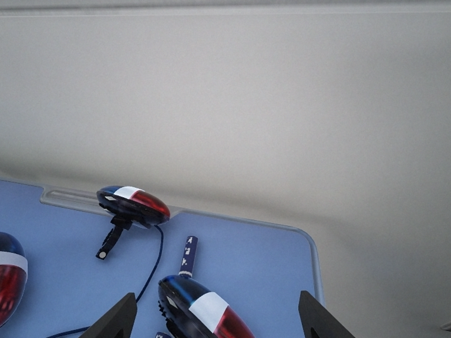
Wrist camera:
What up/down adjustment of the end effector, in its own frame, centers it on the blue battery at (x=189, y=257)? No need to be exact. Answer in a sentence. The gripper's vertical error to the blue battery at (x=189, y=257), expressed in its own frame, is 6 cm down.
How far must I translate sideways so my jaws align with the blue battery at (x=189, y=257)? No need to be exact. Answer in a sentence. Measured left/right from the fingertips, the blue battery at (x=189, y=257) sits 3 cm left.
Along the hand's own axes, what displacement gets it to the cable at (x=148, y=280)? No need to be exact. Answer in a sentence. In the end effector's own frame, reaching the cable at (x=148, y=280) takes a move of 8 cm left, 8 cm down and 8 cm forward.
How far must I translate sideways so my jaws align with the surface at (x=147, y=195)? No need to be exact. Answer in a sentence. Measured left/right from the fingertips, the surface at (x=147, y=195) sits 9 cm left.
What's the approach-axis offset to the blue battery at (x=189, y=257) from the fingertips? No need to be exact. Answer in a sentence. Projected onto the approach axis, the distance from the fingertips to the blue battery at (x=189, y=257) comes to 10 cm.
